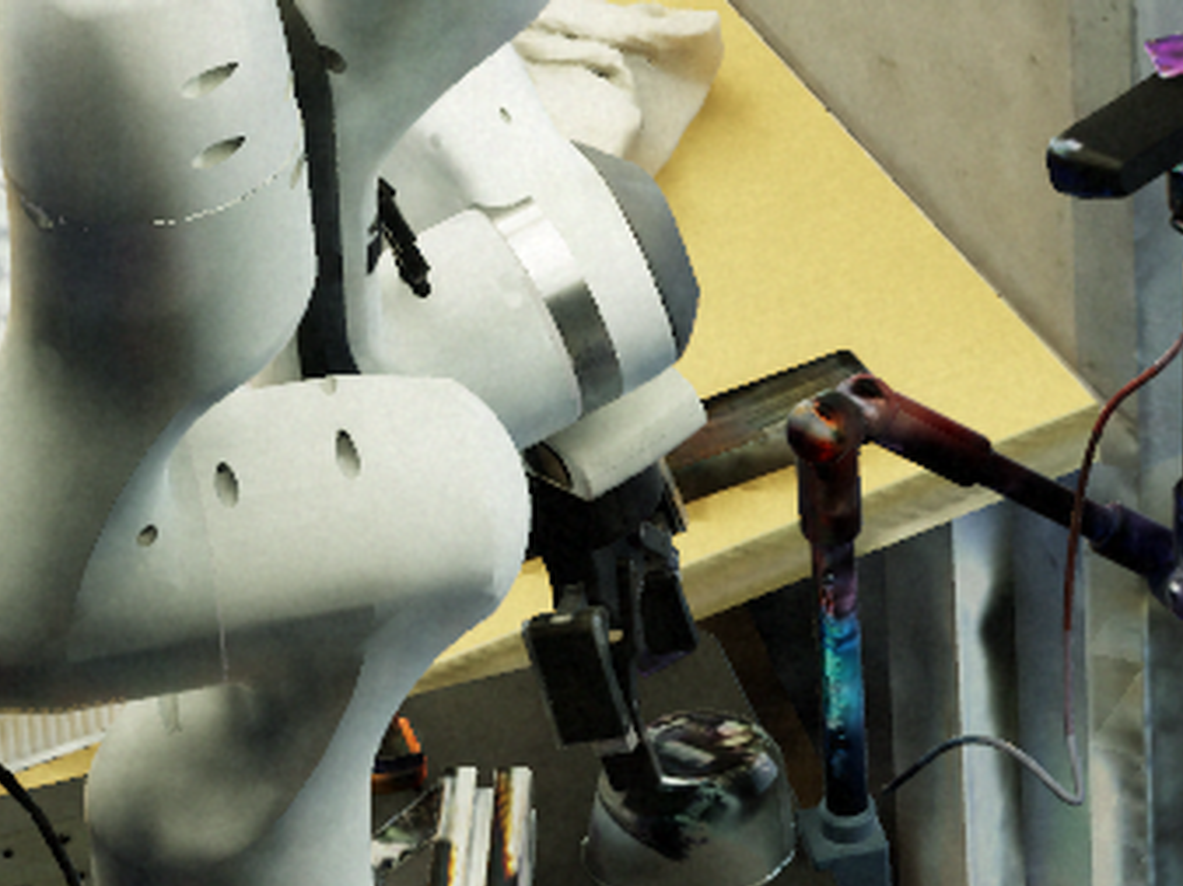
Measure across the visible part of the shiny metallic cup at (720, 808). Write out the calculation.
Real span ≈ 8.4 cm
Edges: (595, 808), (791, 808)
Apparent span = 791 − 595 = 196 px
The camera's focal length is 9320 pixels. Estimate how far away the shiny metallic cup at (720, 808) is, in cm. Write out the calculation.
Depth = focal length × real span / apparent span = 9320 × 8.4 / 196 = 399.4 cm
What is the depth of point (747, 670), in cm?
475.3
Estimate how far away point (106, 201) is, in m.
3.396
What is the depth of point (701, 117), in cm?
456.1
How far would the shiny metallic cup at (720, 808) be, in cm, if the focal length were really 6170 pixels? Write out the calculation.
Depth = focal length × real span / apparent span = 6170 × 8.4 / 196 = 264.4 cm
